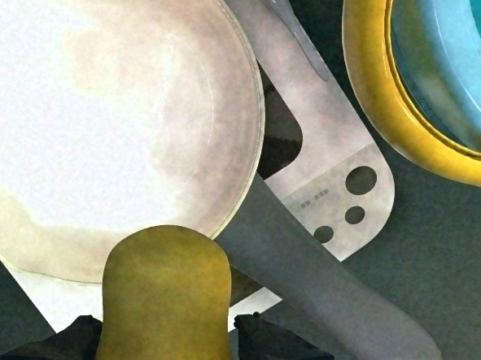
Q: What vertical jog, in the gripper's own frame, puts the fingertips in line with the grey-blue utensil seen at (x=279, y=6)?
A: You'd move 7.5cm up.
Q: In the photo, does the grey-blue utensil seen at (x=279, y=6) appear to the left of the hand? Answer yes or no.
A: No
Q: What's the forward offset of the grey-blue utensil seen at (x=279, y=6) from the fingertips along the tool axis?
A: I'd say 8.9cm.
